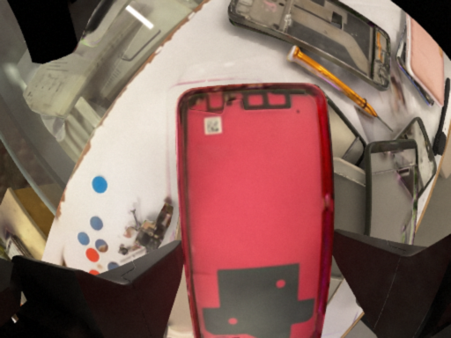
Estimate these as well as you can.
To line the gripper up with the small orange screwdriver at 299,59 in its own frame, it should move 4.2 centimeters to the right and 11.9 centimeters up.
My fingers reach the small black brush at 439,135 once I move 23.7 centimeters to the right, 6.9 centimeters up and 8.0 centimeters forward.
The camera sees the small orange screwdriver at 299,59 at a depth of 15.1 centimeters.
